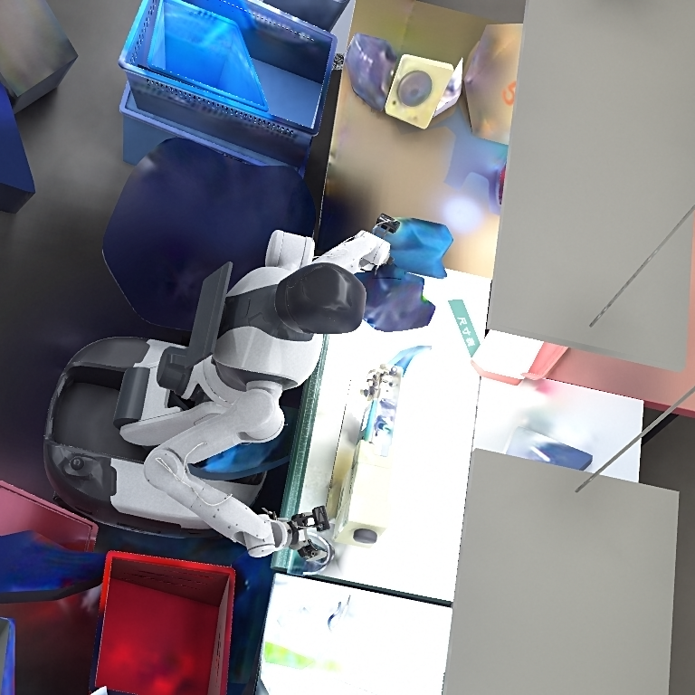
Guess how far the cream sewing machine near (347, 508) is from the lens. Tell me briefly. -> Close to 13.2 feet.
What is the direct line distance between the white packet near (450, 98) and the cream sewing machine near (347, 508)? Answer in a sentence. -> That's roughly 5.0 feet.
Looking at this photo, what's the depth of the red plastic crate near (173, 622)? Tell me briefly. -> 14.5 feet or so.
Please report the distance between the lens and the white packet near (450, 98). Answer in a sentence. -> The depth is 15.6 feet.
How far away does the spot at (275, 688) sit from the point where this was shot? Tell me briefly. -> 13.1 feet from the camera.
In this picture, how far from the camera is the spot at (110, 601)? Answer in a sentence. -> The spot at (110, 601) sits about 14.5 feet away.
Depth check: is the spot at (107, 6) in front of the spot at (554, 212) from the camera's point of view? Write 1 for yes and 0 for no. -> 0
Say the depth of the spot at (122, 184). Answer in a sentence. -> The depth is 17.5 feet.
